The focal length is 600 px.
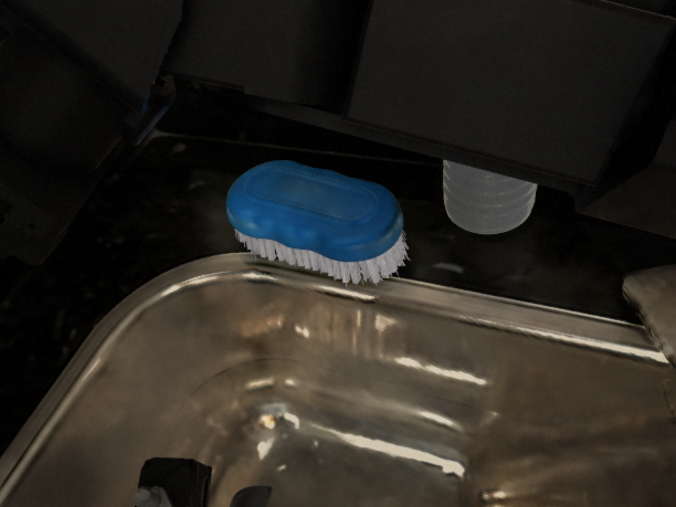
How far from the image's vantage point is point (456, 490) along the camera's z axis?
1.631ft

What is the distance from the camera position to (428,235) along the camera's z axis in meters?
0.425

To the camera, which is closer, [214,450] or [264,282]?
[264,282]

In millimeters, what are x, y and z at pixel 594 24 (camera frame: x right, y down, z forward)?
(85, -75, 200)

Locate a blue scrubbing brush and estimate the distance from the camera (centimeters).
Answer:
(303,224), 39.1 centimeters

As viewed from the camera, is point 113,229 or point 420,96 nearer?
point 420,96

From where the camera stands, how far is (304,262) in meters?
0.413

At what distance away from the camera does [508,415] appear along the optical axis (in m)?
0.446

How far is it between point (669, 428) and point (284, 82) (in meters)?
0.314

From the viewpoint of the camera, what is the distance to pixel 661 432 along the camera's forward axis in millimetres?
372

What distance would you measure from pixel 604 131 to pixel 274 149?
339 millimetres

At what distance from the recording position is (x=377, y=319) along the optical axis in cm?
41.8

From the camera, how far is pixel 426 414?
491mm

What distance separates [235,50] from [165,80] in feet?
0.173

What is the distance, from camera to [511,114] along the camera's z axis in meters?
0.218

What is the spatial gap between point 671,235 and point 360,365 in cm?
26.9

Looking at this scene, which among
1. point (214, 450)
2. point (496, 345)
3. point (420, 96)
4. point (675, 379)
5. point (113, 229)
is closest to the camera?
point (420, 96)

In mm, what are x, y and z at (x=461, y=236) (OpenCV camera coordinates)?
(86, -11, 419)
